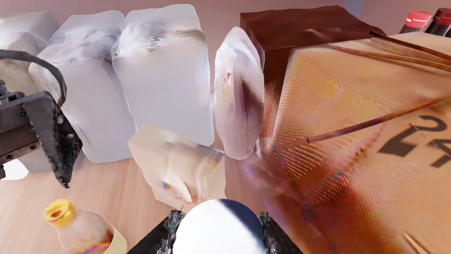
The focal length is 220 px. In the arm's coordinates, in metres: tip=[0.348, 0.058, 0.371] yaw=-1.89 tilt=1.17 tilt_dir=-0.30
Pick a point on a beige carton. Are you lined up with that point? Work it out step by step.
Beige carton: pixel (177, 159)
Going straight down, the gripper lands: below the image
Offset right in the image ≈ -0.080 m
Offset up in the image ≈ 0.161 m
Image right, in the arm's axes = (cos(yaw), sin(yaw)) = (cos(-1.89), sin(-1.89)) = (-0.314, -0.949)
Image up, in the arm's axes = (-sin(yaw), cos(yaw)) = (0.949, -0.314)
Move = offset right × image right + offset up × image up = -0.080 × (-0.314, -0.949) + 0.161 × (0.949, -0.314) = (0.178, 0.025) m
Target = tip + move = (0.348, 0.058) + (0.178, 0.025) = (0.526, 0.083) m
Length of the move = √(0.178² + 0.025²) = 0.180 m
Lined up (within 0.02 m)? 0.180 ≥ 0.02, so no
